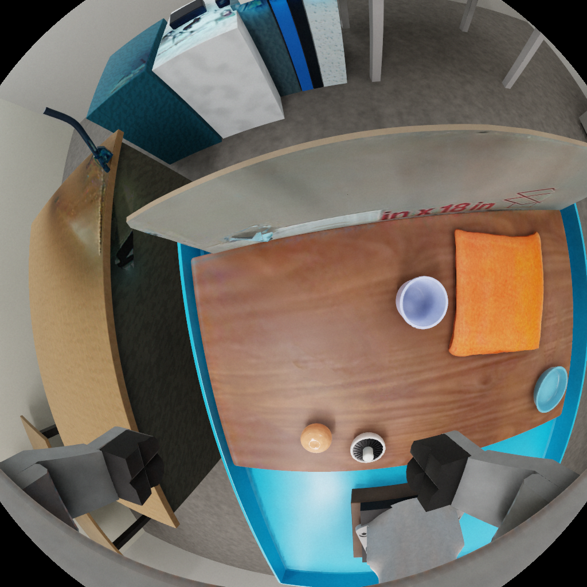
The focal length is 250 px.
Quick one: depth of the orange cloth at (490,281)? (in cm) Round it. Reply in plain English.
Roughly 23 cm.

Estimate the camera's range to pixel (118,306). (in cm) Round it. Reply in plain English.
It's about 58 cm away.

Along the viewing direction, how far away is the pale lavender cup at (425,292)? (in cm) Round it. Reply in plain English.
Looks like 26 cm.

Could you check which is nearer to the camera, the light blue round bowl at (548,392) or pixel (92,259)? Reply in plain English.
The light blue round bowl at (548,392) is the nearer one.

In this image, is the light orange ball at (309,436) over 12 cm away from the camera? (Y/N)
Y.

